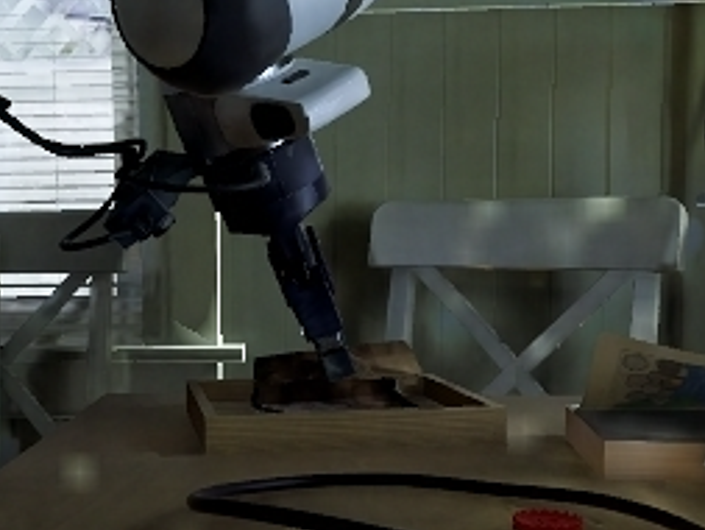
Question: Give the depth of the spot at (221,62) relative to the camera. Roughly is fine.
Answer: Around 0.6 metres.

Question: Give the depth of the chair at (447,241) relative to the camera. Roughly is fine.
Answer: Around 1.5 metres.

Question: Give the depth of the spot at (578,316) relative to the camera. Roughly is fine.
Answer: Around 1.4 metres.

Question: Give the depth of the spot at (572,241) relative to the camera. Roughly is fine.
Answer: Around 1.4 metres.

